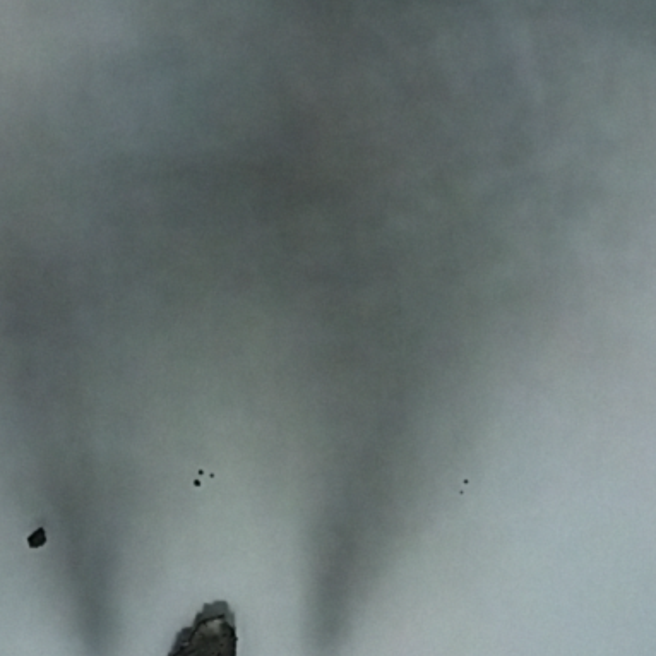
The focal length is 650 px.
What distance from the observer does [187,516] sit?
119mm

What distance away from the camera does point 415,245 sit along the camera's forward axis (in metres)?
0.133

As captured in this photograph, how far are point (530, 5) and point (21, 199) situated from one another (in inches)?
5.02

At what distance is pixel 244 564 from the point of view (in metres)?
0.121

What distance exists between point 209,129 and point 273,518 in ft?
0.259

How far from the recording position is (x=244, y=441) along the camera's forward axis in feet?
0.402

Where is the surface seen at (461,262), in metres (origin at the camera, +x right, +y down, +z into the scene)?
(0.028, -0.014, 0.135)

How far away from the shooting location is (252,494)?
0.401ft

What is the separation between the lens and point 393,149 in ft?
0.439

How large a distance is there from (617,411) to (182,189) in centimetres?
10.7

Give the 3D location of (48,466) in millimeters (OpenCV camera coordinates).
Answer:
(-54, 26, 114)

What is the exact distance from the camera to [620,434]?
141 millimetres

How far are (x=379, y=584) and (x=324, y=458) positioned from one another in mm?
29

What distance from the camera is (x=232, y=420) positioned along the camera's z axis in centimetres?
12.2

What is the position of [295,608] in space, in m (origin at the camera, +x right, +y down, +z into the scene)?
(-0.005, 0.056, 0.122)

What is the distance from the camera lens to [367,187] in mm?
132
